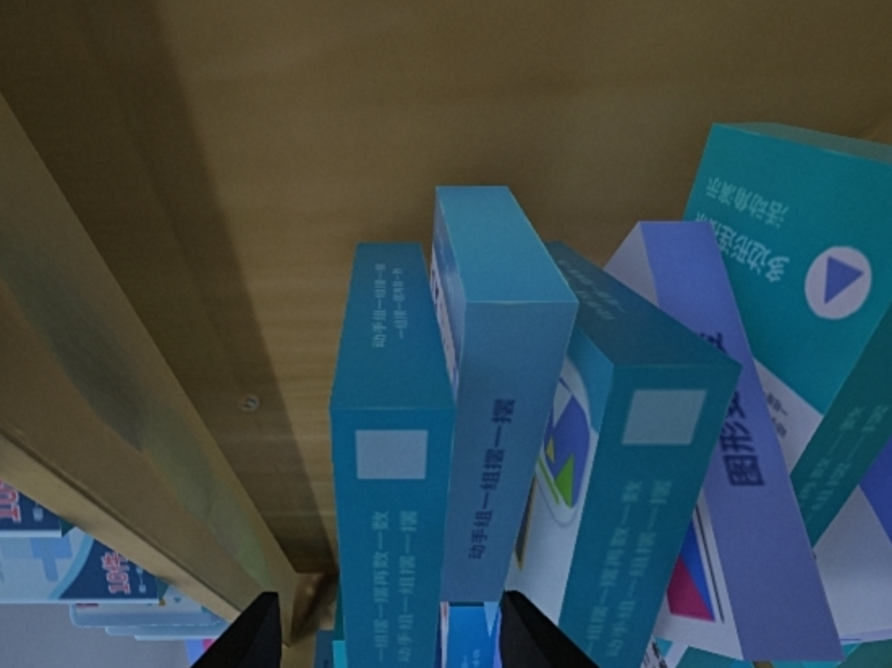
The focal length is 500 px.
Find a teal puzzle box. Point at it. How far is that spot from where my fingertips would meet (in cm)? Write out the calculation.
Where the fingertips would meet: pixel (390, 616), depth ≈ 9.5 cm
Teal puzzle box: pixel (387, 529), depth ≈ 11.9 cm
Forward = object depth - fingertip depth = 11.9 - 9.5 = 2.4 cm
Right of the fingertips ≈ 0.0 cm
Down from the fingertips ≈ -0.8 cm
Total distance = √(forward² + right² + down²) = √(2.4² + 0.0² + (-0.8)²) = 2.5 cm
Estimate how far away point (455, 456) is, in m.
0.141
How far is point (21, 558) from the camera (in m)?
0.316
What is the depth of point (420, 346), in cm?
12.4
